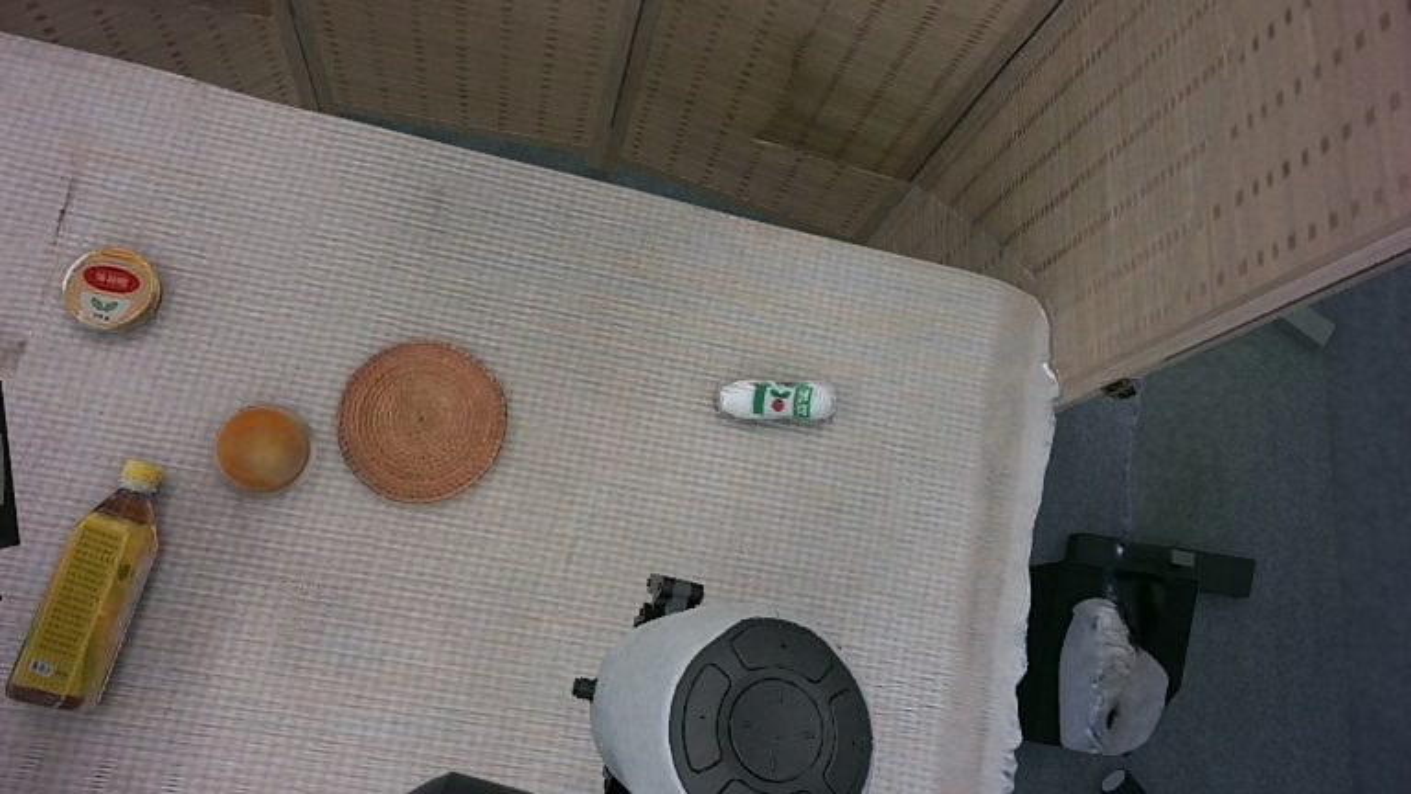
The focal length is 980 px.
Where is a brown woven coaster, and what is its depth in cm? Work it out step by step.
Pixel: (427, 440)
Edges: (336, 421), (506, 421)
Span in pixels = 506 - 336 = 170 px
Actual span ~ 15.8 cm
Depth = focal length * actual span / span in pixels = 980 * 15.8 / 170 = 91.1 cm
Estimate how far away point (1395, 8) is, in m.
0.71
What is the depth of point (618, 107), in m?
1.66
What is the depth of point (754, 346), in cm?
103.3
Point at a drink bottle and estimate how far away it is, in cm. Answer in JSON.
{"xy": [116, 565], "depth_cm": 81.3}
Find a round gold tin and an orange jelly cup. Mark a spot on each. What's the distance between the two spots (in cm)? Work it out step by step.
Round gold tin: at (116, 282), depth ~ 90.4 cm
Orange jelly cup: at (272, 465), depth ~ 87.1 cm
Difference across the image ~ 23.1 cm
Depth difference = 90.4 - 87.1 = 3.3 cm
Distance = sqrt(difference across the image**2 + depth difference**2) = sqrt(23.1**2 + 3.3**2) = 23.3 cm
